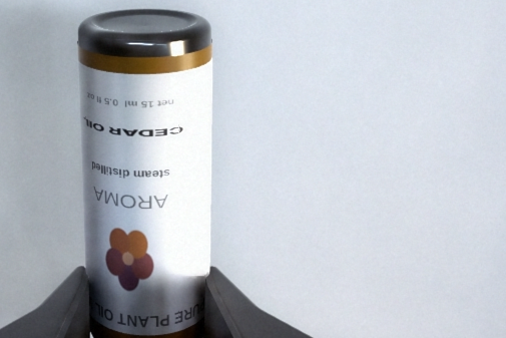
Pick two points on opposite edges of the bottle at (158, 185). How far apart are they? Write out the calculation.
Physical span ≈ 2.3 cm
Edges: (82, 185), (210, 185)
Span in pixels = 210 - 82 = 128 px
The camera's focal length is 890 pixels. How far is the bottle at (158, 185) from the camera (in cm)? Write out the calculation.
Depth = focal length · physical span / span in pixels = 890 · 2.3 / 128 = 16.0 cm
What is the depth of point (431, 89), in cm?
20.1
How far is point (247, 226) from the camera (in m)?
0.21
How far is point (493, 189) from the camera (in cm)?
20.8
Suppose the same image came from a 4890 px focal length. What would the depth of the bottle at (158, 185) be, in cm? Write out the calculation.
Depth = focal length · physical span / span in pixels = 4890 · 2.3 / 128 = 87.9 cm
